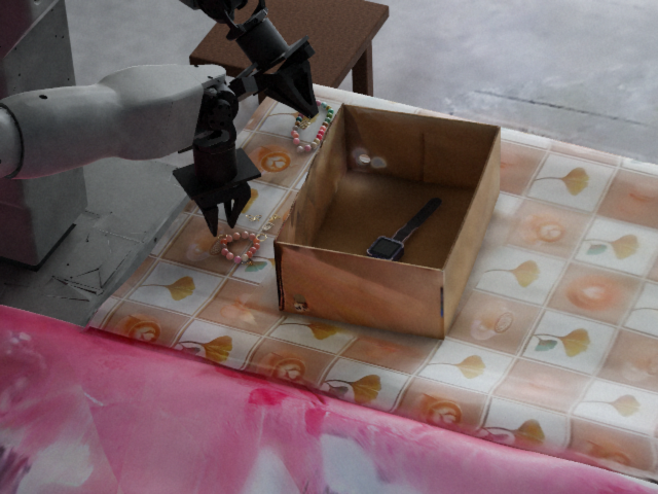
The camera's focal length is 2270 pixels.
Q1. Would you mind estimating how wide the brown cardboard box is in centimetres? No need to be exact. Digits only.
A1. 26

